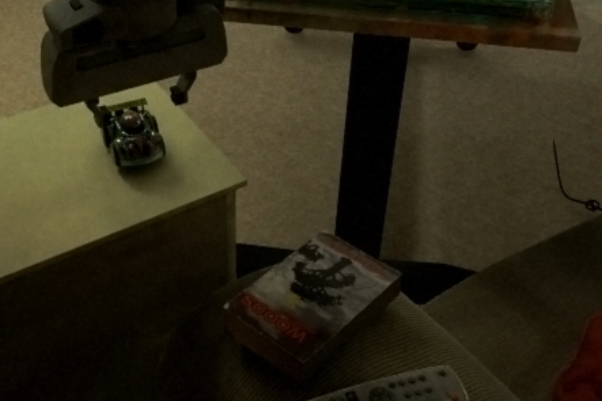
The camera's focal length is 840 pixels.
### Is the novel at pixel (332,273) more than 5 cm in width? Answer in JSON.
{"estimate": true}

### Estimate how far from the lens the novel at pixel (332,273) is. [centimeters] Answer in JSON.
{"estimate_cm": 90.3}

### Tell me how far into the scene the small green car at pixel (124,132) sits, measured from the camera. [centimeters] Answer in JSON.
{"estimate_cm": 97.5}

